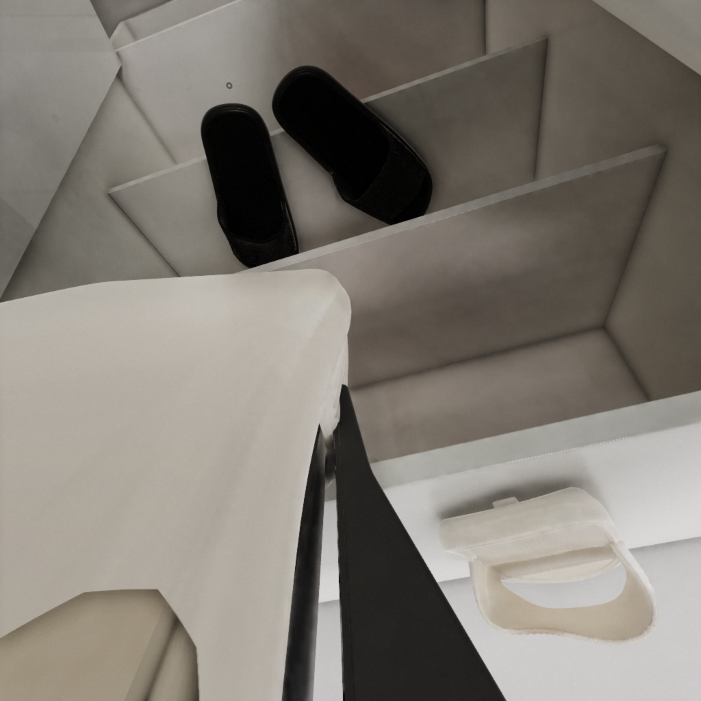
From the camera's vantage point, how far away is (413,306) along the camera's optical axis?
17.50 inches

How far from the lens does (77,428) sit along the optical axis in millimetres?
26

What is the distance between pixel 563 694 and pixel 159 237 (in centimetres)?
70.4

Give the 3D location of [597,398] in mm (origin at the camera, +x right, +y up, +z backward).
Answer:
(276, -53, -472)

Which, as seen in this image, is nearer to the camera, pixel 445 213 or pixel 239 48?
pixel 445 213

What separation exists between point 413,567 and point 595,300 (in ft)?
1.626

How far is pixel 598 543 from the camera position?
10.28 inches

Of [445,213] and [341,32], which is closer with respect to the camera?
[445,213]

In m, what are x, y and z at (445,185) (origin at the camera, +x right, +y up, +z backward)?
(0.137, 0.238, -0.611)

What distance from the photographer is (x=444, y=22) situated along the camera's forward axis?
0.651 meters

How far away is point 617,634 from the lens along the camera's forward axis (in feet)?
0.807

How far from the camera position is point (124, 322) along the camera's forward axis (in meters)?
0.065

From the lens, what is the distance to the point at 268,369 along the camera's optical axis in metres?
0.038

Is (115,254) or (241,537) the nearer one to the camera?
(241,537)

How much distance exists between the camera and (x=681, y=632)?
0.363 metres

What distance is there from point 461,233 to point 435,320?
0.390ft
